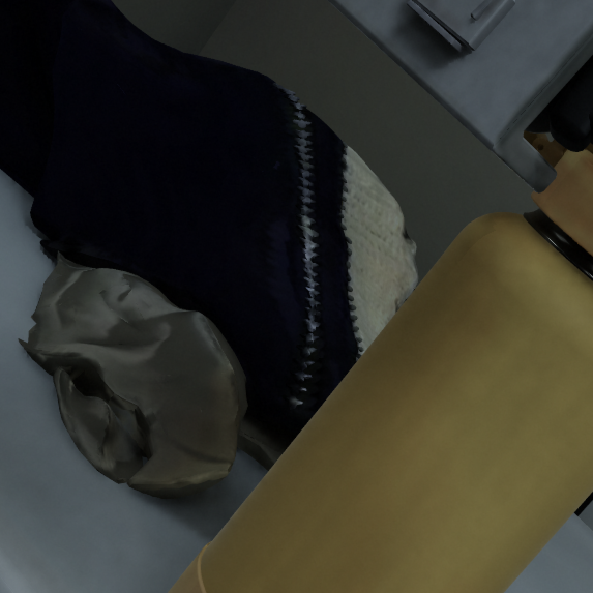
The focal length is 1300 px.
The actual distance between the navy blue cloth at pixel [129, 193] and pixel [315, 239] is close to 11.6cm.
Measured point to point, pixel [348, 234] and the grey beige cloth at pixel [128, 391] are 20.0cm apart.
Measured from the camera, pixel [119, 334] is 68.2cm away.
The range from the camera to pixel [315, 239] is 74.3cm.
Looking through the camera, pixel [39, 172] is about 87.5cm away.
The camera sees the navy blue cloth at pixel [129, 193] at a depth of 77.4cm.
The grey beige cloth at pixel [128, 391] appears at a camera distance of 63.9cm.
